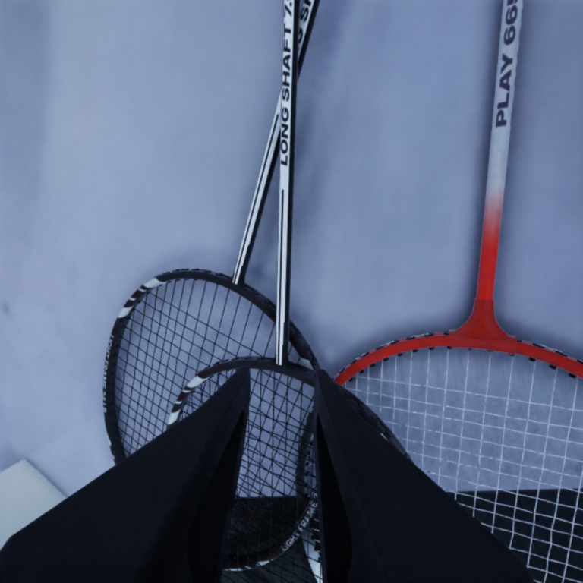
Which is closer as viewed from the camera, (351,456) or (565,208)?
(351,456)

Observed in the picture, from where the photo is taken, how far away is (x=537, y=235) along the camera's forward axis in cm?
15.1

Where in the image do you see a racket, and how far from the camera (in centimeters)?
(285,246), 16.3 centimeters

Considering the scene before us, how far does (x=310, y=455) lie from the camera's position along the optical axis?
0.718ft

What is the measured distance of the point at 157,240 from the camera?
0.235m

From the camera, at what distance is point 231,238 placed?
0.212 m

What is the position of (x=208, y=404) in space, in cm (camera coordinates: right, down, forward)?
(-2.1, 2.8, 8.1)

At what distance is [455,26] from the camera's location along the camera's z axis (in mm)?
149

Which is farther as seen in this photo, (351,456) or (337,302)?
(337,302)

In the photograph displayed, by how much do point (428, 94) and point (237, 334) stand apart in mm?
177

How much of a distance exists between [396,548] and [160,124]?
0.818 ft

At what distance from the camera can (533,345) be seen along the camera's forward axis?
5.95 inches

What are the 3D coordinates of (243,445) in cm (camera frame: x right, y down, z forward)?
(-1.6, 5.0, 10.5)

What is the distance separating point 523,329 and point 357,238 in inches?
3.72

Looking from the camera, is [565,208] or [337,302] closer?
[565,208]

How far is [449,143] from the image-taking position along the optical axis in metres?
0.157

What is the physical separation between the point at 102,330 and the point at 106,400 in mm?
58

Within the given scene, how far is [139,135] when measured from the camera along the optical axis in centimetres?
22.5
